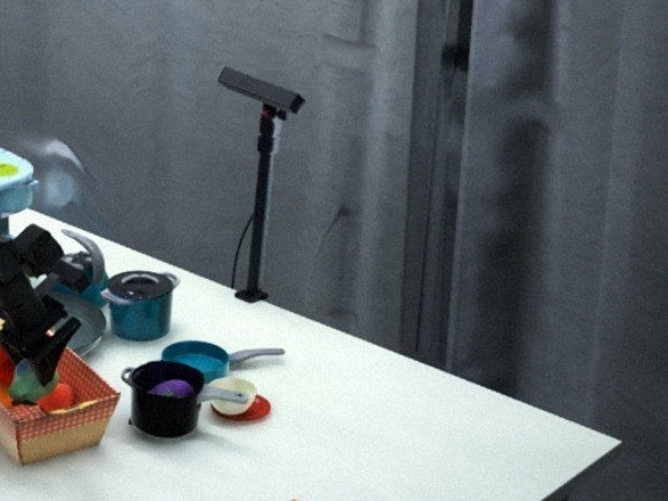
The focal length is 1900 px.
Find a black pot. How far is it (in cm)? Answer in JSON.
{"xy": [155, 420], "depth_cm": 293.1}
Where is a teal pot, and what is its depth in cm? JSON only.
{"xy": [147, 328], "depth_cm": 324.0}
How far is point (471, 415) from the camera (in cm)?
302.6
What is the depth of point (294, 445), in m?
2.94
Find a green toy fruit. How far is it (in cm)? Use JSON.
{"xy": [24, 394], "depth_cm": 289.8}
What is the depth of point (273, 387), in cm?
310.8
